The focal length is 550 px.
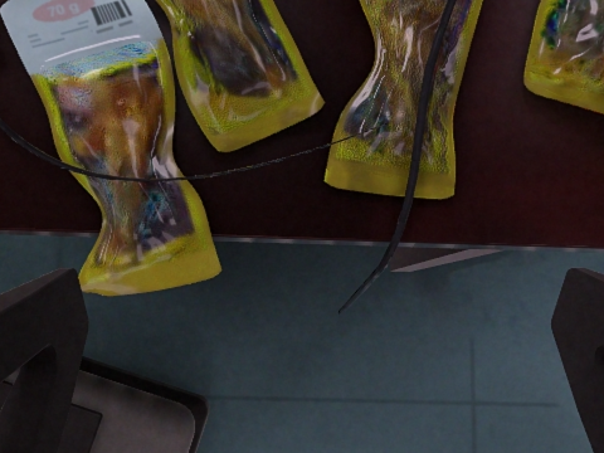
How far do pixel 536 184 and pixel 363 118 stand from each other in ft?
0.343

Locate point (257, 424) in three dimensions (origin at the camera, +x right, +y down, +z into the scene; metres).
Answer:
(-0.084, 0.371, 1.033)

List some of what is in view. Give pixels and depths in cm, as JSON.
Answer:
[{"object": "black cable", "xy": [448, 14], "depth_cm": 28.0}, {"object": "yellow snack packet", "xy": [271, 89], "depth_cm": 30.5}]

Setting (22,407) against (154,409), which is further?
(154,409)

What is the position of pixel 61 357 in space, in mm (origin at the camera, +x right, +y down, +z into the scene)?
(-41, 22, 93)

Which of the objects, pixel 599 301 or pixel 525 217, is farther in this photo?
pixel 525 217

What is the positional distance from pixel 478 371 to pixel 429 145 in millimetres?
860

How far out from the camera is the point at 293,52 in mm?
308

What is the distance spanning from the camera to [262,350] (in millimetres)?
1051

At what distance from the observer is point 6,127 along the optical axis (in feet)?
0.945

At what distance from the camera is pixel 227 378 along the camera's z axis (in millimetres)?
1042

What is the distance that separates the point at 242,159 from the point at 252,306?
0.776m

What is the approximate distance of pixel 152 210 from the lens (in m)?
0.289

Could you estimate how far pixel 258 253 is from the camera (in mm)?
1075

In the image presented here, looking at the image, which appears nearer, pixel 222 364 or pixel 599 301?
pixel 599 301

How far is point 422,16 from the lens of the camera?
0.307m

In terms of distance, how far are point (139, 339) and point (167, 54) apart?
2.732ft

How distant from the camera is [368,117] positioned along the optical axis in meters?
0.309
